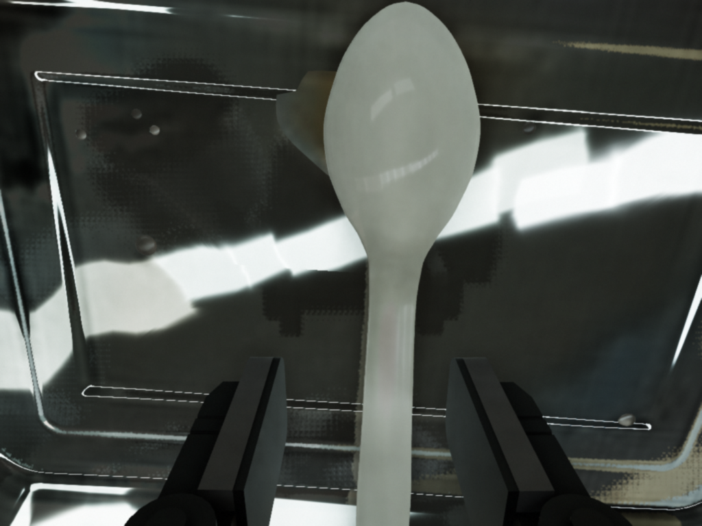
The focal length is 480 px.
Question: I need to know which of the white spoon and the spot at (184,94) is closer to the gripper fingertips.
Answer: The white spoon

Question: Does the TCP fall short of the spot at (190,240) after 3 inches along its heading? Write 1 for yes and 0 for no.
Answer: 0

Question: From the wrist cam's point of view, where is the spot at (190,240) relative to the gripper's aim, horizontally and vertically?
Answer: Left: 1.7 inches, up: 1.1 inches

